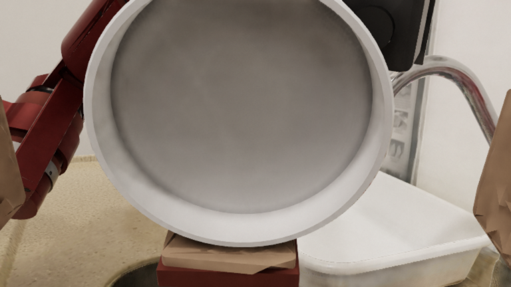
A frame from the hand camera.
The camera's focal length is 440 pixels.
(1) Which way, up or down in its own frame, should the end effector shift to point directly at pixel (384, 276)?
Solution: The gripper should go down.
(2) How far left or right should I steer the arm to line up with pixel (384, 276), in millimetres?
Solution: 115 mm to the right, approximately.
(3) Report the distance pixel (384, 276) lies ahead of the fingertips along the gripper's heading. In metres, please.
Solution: Approximately 0.254 m.
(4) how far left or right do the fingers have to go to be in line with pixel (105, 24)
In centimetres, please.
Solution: About 12.9 cm to the left.
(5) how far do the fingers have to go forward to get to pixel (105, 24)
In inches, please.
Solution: Approximately 11.7 in.
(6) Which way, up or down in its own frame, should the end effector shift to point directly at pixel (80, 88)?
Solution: The gripper should go down.
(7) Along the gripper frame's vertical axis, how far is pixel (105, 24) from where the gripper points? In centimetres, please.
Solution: It's 4.7 cm down in the gripper's frame.
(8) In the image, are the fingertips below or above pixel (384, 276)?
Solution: In the image, the fingertips are above pixel (384, 276).
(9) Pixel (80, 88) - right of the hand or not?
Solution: no
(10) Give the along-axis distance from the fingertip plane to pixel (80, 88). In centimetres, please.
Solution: 35.5 cm forward.
